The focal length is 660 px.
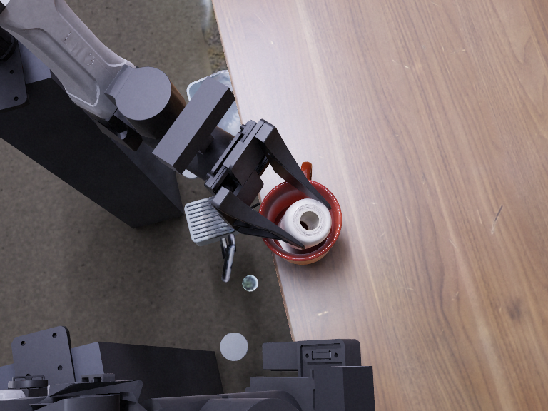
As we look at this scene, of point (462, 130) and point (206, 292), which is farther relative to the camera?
point (206, 292)

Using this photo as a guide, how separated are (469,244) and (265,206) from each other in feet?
0.838

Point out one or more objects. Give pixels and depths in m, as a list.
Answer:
- whitish cylinder [320, 231]: 0.689 m

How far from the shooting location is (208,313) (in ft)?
5.453

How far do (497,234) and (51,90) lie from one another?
62.8cm

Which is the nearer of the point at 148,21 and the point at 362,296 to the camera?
the point at 362,296

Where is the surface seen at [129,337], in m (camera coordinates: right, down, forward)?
(-0.366, 0.336, 1.663)

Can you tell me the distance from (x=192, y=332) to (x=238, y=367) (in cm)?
14.5

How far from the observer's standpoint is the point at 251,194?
2.344 feet

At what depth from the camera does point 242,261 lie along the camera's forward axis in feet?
5.532

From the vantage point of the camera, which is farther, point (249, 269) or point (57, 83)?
point (249, 269)

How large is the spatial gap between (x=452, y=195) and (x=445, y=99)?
125 millimetres

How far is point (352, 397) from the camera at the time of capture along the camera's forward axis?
37.9 centimetres

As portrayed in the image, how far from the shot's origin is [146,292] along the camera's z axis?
1.687 meters

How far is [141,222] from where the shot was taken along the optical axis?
5.534 ft

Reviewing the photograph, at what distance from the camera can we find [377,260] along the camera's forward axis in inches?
31.25

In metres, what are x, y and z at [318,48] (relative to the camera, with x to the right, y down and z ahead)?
(0.059, -0.207, 0.864)

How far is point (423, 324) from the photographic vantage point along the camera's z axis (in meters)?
0.772
